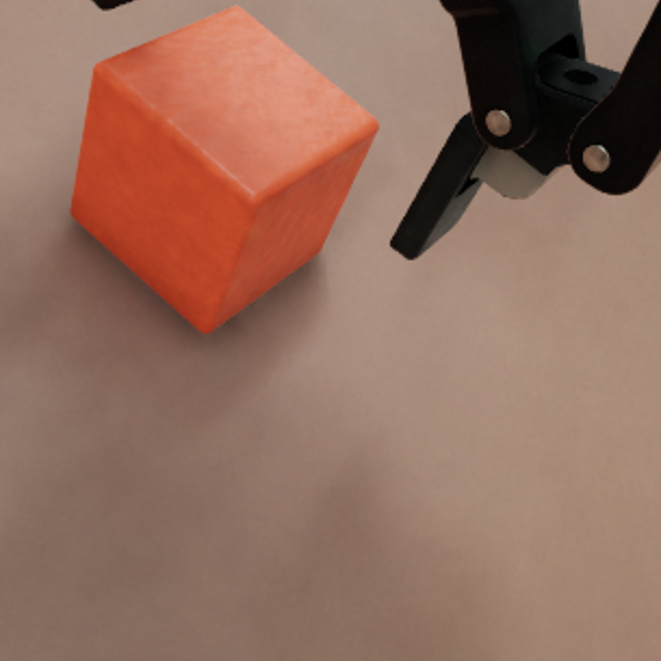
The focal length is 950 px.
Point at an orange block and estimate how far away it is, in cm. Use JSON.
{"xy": [209, 224], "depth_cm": 21.7}
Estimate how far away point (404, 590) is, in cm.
22.2
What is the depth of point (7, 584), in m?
0.19
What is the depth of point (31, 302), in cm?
23.1
